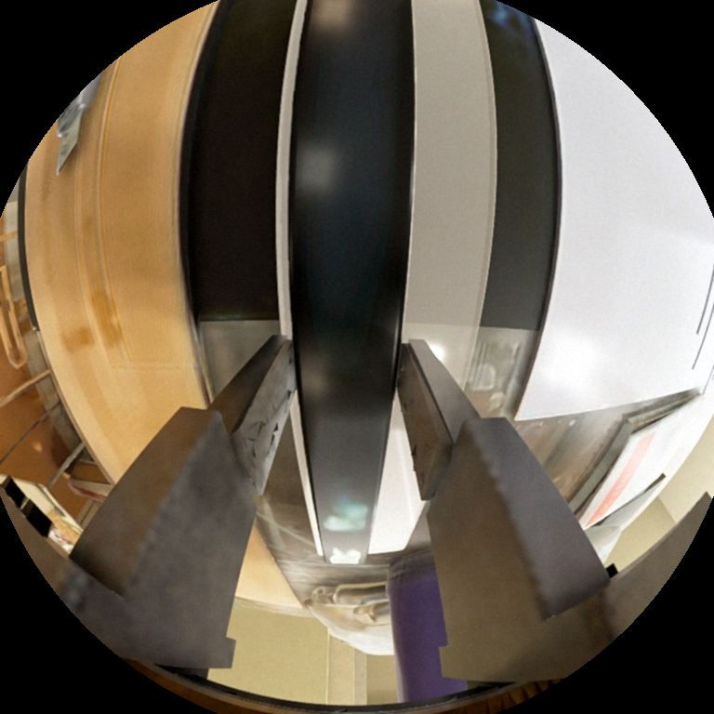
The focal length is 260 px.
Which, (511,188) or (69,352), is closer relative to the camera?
(511,188)

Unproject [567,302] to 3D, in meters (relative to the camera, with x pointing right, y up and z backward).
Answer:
(0.084, 0.022, -0.080)

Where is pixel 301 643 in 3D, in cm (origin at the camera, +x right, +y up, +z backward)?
(-24.4, -126.7, -64.6)

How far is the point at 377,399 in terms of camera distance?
0.227 ft

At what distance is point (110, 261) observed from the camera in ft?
0.223

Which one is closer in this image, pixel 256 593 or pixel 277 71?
pixel 277 71

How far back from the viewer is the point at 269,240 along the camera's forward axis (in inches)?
2.94

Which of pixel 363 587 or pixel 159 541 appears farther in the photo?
pixel 363 587

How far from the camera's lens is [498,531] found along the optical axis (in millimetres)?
20

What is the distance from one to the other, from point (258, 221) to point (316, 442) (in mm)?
71

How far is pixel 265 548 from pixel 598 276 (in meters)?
0.270

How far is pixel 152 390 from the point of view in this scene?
9.5cm

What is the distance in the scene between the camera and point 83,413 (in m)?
0.106

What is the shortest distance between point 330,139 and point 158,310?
84 mm

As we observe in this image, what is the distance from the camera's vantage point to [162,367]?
90 millimetres

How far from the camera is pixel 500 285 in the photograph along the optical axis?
0.266ft

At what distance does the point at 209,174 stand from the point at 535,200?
11.1cm

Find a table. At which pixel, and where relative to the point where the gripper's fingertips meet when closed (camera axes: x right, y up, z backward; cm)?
(78, 449), offset (-123.9, -41.0, -57.4)
